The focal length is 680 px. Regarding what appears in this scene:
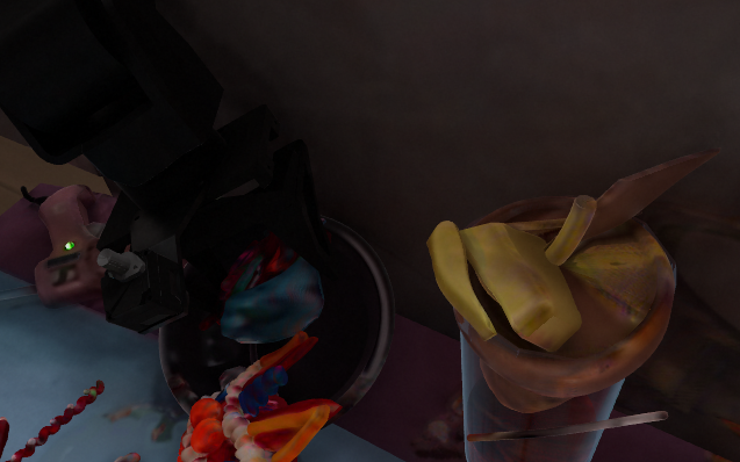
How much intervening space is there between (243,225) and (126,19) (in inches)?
4.30

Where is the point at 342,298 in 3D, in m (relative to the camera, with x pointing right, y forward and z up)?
(-0.019, 0.455, -0.045)

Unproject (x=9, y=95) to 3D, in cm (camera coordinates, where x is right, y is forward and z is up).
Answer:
(-15.9, 29.4, 6.0)

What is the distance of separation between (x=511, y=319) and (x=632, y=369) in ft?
0.178

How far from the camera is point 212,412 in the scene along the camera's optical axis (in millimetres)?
320

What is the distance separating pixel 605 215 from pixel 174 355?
11.01 inches

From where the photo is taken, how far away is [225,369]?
44.3 cm

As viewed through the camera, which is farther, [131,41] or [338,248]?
[338,248]

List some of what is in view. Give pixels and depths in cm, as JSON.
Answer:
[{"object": "pink glue gun", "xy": [65, 228], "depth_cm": 53.0}]

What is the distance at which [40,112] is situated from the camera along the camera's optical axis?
301mm

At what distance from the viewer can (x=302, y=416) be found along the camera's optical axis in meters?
0.293

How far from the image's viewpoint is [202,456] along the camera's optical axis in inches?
12.12

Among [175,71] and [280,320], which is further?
[280,320]

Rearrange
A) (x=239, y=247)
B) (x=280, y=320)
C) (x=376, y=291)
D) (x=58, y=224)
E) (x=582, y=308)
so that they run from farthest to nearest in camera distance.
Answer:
(x=58, y=224)
(x=239, y=247)
(x=376, y=291)
(x=280, y=320)
(x=582, y=308)

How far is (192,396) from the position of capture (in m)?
0.408

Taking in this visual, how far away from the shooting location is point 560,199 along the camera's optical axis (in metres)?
0.299

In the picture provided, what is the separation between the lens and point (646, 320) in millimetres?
251

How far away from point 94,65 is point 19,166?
1.733 meters
